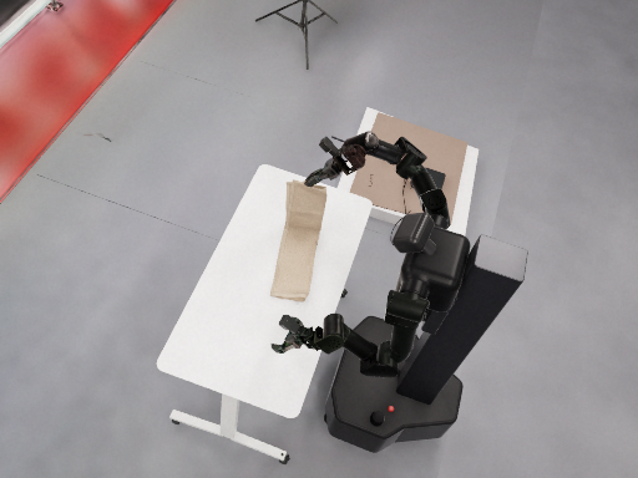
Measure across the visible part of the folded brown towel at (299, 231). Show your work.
Actual size ~ 49.4 cm
Endpoints: (291, 299), (306, 186)
Size in the image = sqrt((306 - 291)**2 + (299 - 186)**2) = 114 px
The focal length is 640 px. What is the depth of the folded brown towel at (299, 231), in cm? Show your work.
Depth = focal length * actual size / size in the image = 640 * 49.4 / 114 = 277.3 cm
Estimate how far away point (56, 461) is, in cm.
300.9
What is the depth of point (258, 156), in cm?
429.7
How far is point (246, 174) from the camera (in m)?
4.187
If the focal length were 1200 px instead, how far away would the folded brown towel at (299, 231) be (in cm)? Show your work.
Depth = focal length * actual size / size in the image = 1200 * 49.4 / 114 = 520.0 cm
